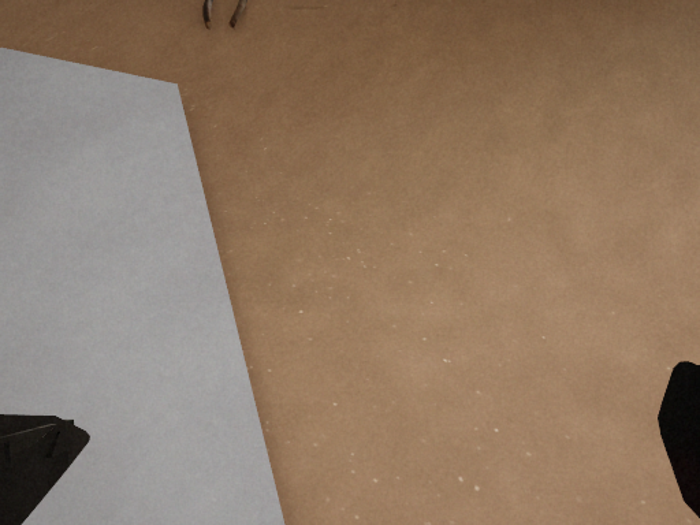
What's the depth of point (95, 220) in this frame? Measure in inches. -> about 20.1 in
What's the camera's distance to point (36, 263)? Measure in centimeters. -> about 47.9 cm
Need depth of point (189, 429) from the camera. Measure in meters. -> about 0.386 m
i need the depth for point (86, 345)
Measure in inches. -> about 16.9 in
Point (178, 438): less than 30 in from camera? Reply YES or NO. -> YES
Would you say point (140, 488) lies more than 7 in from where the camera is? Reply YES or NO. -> YES
